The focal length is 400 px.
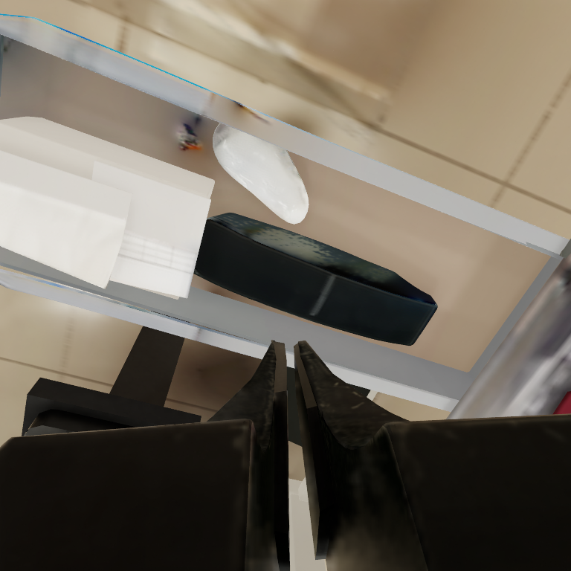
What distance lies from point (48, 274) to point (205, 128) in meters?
0.112

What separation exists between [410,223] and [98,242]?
0.173m

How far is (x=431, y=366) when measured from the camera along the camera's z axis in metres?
0.282

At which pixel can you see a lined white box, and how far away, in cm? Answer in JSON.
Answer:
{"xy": [150, 233], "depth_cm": 19.7}

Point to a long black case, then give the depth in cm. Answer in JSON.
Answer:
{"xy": [317, 293], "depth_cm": 23.5}

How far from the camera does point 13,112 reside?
0.190 m

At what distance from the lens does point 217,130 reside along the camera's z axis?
205mm

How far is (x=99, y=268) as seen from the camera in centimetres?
19.7

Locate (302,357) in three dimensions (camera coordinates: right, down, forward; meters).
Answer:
(0.005, 0.022, 0.121)

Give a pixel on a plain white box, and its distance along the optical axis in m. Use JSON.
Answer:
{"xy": [64, 224], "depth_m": 0.187}

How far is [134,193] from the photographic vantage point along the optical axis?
0.189m

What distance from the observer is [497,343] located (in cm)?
27.7

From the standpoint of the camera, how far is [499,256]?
255 mm

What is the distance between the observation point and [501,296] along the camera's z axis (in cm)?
26.8

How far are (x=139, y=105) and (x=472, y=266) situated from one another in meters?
0.217

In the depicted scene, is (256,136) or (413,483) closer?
(413,483)

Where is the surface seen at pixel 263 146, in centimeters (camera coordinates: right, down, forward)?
(-1.1, -7.1, 20.6)

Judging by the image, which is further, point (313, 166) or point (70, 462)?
point (313, 166)

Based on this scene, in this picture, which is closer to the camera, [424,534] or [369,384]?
[424,534]

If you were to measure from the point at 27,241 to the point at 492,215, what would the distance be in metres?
0.226
